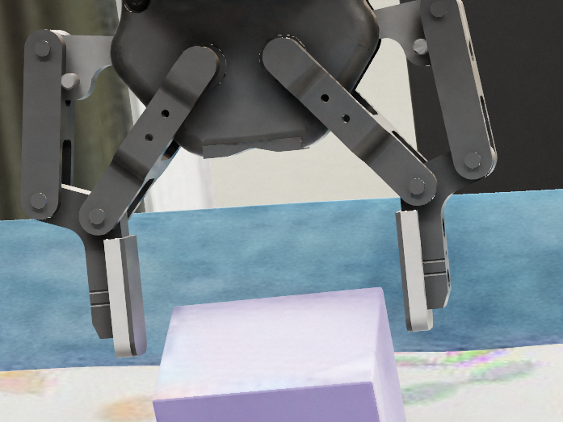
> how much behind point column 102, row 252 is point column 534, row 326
about 0.160 meters
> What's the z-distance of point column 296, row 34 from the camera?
about 1.039 meters
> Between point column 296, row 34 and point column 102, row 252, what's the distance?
about 0.092 meters
